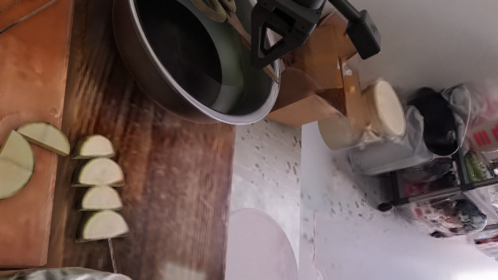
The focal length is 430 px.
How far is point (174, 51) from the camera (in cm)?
60.2
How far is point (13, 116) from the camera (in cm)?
39.0
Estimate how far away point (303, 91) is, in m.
1.860
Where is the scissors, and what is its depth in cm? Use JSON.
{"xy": [220, 13], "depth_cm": 49.1}
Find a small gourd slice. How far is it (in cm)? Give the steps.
Location: (40, 131)
Edge pixels: (21, 124), (69, 145)
Apparent size = √((69 - 21)² + (145 - 124)²) = 52 px
True size ≈ 4.6 cm
Distance from the camera = focal length · true size / apparent size = 430 · 4.6 / 52 = 38.0 cm
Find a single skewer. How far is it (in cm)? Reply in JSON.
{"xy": [20, 20], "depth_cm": 41.8}
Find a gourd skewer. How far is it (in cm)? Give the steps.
Location: (94, 170)
Edge pixels: (77, 205), (121, 202)
Apparent size = √((121 - 77)² + (205 - 202)²) = 44 px
True size ≈ 4.6 cm
Distance from the camera = focal length · true size / apparent size = 430 · 4.6 / 44 = 45.0 cm
